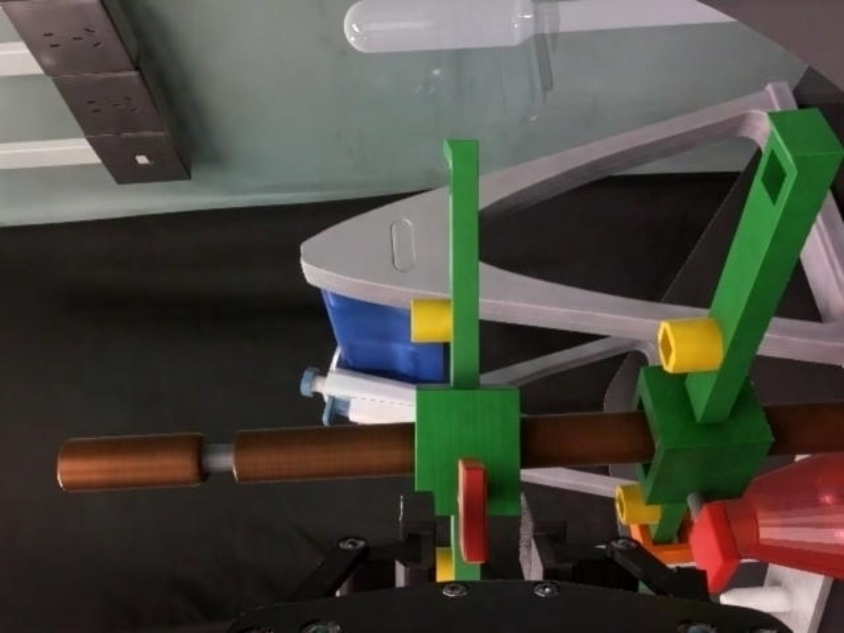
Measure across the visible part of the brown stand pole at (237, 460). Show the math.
Actual size ≈ 1.3 cm
Edge pixels: (236, 436), (238, 481)
Size in pixels = √((238 - 236)² + (481 - 436)²) = 45 px
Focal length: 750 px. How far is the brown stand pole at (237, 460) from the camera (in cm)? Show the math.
Depth = focal length × actual size / size in pixels = 750 × 1.3 / 45 = 21.7 cm
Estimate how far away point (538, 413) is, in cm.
90.9
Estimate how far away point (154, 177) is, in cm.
87.0
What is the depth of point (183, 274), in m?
0.95
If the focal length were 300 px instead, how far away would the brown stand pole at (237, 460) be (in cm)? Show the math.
Depth = focal length × actual size / size in pixels = 300 × 1.3 / 45 = 8.7 cm
